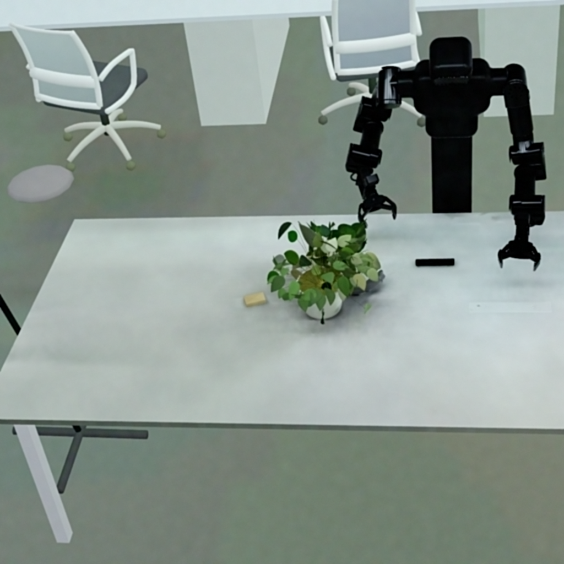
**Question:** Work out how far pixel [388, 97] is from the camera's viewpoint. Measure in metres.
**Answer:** 3.98

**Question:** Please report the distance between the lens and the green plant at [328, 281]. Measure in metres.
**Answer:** 3.76

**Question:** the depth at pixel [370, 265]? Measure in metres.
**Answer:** 3.85

